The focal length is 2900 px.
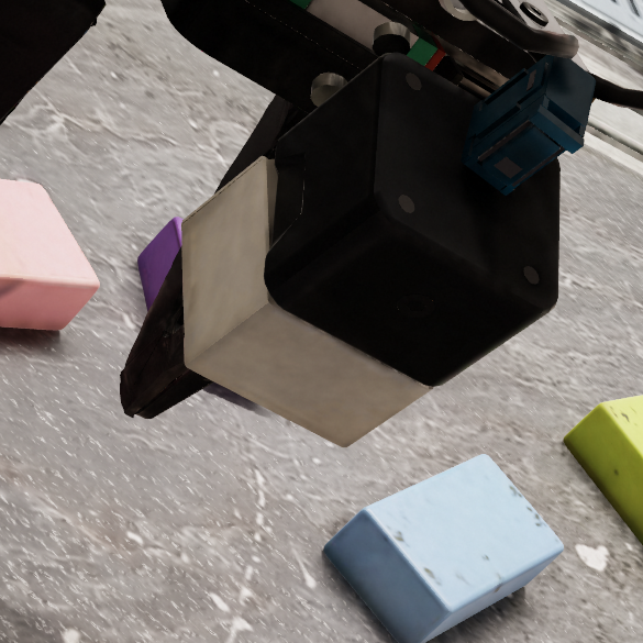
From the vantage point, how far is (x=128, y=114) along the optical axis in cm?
68.7

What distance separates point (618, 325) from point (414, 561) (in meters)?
0.204

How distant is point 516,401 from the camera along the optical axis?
717 millimetres

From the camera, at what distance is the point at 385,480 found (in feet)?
2.125

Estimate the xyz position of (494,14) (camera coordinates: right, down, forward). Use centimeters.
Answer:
(2.2, -4.0, 37.8)

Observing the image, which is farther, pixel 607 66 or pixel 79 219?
pixel 607 66

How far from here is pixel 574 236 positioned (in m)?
0.811

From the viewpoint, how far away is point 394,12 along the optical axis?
0.465 metres

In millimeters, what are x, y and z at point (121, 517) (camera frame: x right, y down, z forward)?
(-39, 39, 570)

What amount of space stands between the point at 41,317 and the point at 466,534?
105 mm

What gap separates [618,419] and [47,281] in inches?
7.25

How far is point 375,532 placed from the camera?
23.72 inches

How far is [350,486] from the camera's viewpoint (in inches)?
25.04

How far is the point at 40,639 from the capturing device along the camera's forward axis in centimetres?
52.6

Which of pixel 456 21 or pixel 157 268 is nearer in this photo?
pixel 456 21

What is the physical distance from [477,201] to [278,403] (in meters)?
0.044

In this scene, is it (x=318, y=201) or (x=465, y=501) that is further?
(x=465, y=501)
